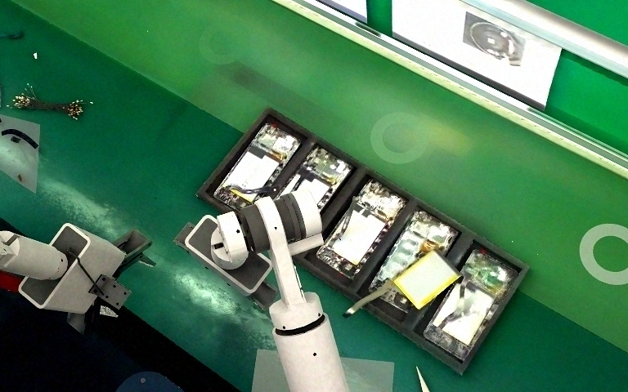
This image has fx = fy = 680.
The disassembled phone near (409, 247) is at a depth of 105.8 cm.
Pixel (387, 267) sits 104.9 cm from the camera.
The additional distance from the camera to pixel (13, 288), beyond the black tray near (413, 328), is 78.2 cm.
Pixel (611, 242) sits 105.0 cm from the camera.
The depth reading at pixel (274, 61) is 124.0 cm.
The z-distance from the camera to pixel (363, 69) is 121.4 cm.
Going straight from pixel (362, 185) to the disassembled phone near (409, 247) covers 12.9 cm.
